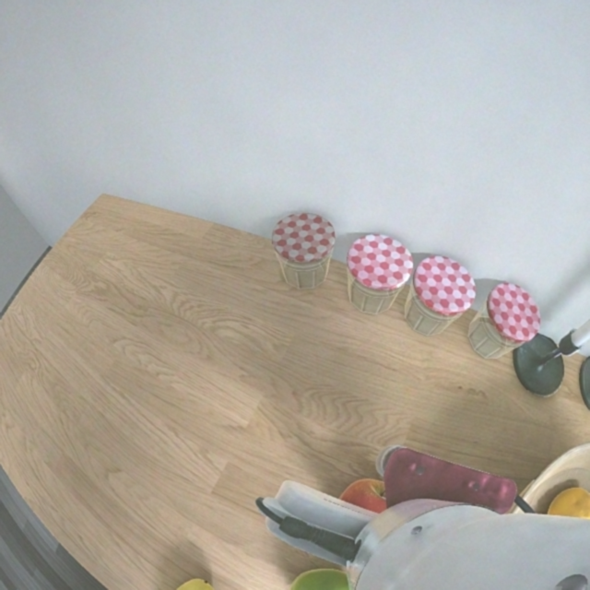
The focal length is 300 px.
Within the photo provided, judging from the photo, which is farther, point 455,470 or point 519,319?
point 519,319

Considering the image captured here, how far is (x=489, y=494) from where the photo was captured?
13.9 centimetres

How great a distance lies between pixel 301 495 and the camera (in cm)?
15.7

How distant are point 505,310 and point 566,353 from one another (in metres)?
0.13

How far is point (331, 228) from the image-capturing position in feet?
1.36

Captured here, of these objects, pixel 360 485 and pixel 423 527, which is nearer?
pixel 423 527

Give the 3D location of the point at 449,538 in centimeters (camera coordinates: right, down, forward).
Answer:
(4.9, 7.7, 6.5)

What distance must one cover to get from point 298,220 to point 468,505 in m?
0.39

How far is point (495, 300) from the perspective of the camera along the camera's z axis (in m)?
0.34

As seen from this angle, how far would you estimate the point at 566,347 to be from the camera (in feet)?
0.98

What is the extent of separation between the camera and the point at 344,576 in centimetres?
22.1

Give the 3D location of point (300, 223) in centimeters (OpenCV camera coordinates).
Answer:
(0.9, -10.2, 42.4)

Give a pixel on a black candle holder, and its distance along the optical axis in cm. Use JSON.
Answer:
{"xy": [541, 353], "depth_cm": 37.4}

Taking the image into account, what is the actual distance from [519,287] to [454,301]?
0.389 ft

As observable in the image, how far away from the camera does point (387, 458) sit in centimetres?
16.6

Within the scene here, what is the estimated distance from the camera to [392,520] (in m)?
0.12

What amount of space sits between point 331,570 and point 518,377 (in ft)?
1.23

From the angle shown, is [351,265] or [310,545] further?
[351,265]
